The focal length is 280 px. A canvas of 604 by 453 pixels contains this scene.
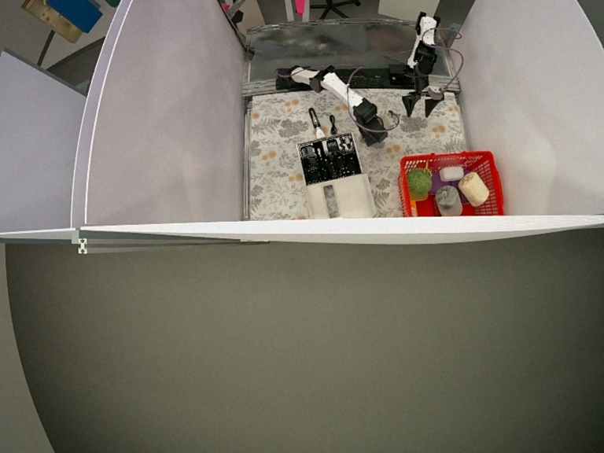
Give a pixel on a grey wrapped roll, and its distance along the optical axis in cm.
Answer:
(451,201), 105.1 cm

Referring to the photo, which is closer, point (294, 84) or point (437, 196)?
point (437, 196)

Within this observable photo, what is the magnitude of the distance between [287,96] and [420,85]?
28.15 inches

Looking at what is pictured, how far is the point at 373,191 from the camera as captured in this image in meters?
1.273

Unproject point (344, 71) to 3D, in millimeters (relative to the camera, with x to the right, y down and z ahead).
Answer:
(224, -828, 1317)

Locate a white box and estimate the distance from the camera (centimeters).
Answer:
(340, 190), 122.8 centimeters

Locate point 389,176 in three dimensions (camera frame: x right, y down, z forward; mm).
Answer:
(417, -237, 1267)

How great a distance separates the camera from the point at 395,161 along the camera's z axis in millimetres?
1266

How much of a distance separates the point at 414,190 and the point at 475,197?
272 millimetres

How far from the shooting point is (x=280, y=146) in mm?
1337

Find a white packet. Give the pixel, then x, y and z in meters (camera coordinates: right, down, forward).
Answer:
(457, 171), at (0.694, -0.248, 1.096)

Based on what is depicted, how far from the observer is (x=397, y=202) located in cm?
125.7

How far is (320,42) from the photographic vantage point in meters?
1.346

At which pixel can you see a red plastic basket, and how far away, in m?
(499, 201), 0.974 m

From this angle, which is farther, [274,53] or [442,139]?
[274,53]

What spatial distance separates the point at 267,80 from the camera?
1.370m

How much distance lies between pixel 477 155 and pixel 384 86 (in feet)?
1.978

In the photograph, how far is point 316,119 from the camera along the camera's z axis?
1280 mm

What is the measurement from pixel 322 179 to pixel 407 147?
0.454 metres

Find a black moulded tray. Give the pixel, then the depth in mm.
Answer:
(322, 170), 1292 mm

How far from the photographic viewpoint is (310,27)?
1.359 meters

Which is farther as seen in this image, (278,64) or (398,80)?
(278,64)

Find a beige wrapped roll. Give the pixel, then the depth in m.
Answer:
[467, 186], 1.011 m
